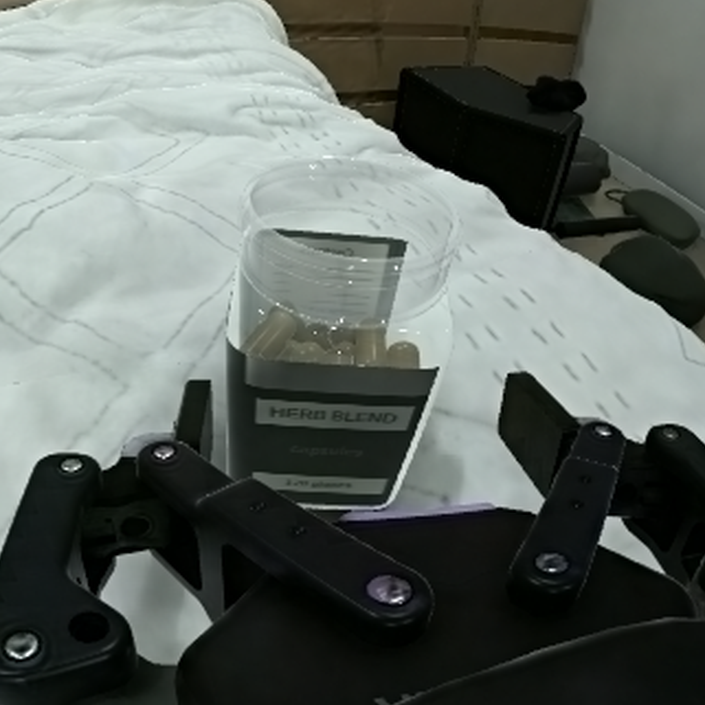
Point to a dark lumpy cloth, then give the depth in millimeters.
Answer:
[574,93], 1410 millimeters

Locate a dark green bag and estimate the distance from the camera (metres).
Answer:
[670, 233], 1.757 metres

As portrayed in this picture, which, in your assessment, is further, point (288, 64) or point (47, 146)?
point (288, 64)

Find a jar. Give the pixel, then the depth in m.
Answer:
(363, 227), 0.195 m

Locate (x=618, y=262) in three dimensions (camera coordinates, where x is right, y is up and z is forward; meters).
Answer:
(0.783, 0.238, 1.499)

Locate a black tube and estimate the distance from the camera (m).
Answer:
(622, 220), 1.787 m

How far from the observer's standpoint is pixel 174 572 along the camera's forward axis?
0.355ft

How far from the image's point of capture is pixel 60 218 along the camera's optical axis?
9.86 inches

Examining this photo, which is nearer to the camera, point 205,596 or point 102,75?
point 205,596

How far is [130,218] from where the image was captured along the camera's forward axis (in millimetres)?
280

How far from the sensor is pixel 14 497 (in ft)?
0.51

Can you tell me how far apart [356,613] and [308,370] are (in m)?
0.09

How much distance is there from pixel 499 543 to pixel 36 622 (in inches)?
2.93

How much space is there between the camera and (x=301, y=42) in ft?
4.76

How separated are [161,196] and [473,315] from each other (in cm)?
18.6

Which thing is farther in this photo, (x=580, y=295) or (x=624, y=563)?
(x=580, y=295)

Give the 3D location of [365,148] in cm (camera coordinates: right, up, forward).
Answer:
(1.2, 15.4, 40.5)

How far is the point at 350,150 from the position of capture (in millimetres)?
397

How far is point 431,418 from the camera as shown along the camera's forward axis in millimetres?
236

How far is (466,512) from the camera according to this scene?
0.10 meters

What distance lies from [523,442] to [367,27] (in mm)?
1738
